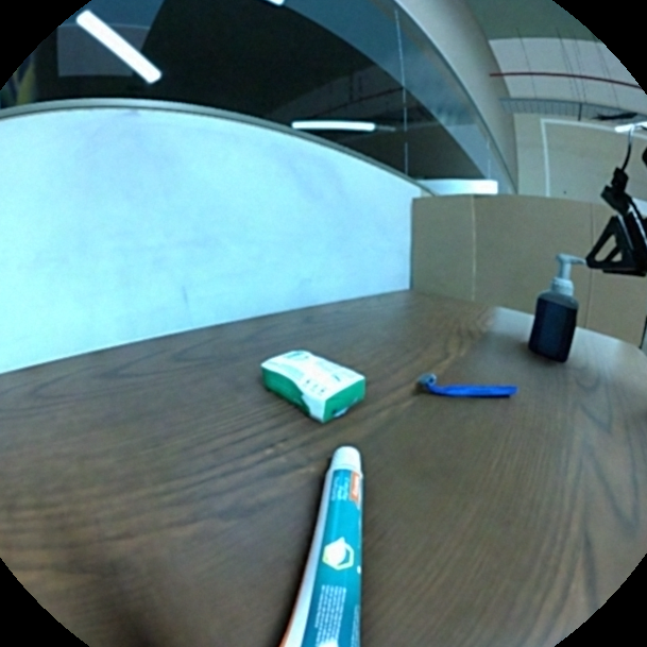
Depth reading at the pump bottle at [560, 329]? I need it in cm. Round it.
31 centimetres.

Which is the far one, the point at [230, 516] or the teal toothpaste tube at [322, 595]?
The point at [230, 516] is more distant.

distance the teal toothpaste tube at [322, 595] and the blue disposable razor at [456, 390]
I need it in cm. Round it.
Somewhere around 23 centimetres.

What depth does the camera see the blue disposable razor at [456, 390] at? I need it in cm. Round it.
I'd estimate 25 centimetres.

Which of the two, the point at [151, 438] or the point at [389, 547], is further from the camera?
I think the point at [151, 438].

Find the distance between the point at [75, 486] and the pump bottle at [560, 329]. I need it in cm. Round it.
Approximately 58 centimetres.

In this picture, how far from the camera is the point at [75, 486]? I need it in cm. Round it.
Roughly 10 centimetres from the viewpoint.

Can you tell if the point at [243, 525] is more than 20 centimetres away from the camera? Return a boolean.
false

